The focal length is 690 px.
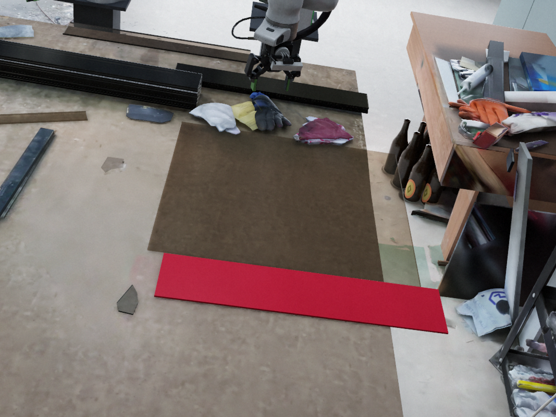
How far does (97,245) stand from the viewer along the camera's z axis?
1436mm

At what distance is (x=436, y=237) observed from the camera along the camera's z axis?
9.633ft

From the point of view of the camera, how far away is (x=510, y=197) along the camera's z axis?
321.0 centimetres

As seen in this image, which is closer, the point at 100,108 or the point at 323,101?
the point at 100,108

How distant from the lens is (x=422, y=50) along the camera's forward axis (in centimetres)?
277.3

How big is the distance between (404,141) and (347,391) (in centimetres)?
206.3

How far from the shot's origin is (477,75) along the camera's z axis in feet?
8.285

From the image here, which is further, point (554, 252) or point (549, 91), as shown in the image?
point (549, 91)

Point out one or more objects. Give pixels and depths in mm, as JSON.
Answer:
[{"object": "work glove", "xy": [262, 101], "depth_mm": 1941}, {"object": "large brown sheet", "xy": [257, 207], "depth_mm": 1612}, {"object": "sealant tube", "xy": [484, 71], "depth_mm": 2558}, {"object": "long black slab", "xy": [168, 79], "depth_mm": 1902}, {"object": "long brown strip", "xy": [200, 47], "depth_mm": 2214}, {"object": "red strip", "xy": [342, 298], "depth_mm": 1424}]

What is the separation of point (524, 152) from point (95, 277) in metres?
1.405

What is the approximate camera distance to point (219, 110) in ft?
6.173

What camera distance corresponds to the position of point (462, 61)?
2.681 meters

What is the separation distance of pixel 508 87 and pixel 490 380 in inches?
42.61

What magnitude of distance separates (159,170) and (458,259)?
4.301 ft

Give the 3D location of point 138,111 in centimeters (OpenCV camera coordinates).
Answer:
(-37.5, -26.0, 185.3)

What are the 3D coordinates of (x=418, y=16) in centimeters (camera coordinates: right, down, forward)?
(61.6, -84.5, 303.5)

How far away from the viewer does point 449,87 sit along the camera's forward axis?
8.220ft

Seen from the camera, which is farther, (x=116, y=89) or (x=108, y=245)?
(x=116, y=89)
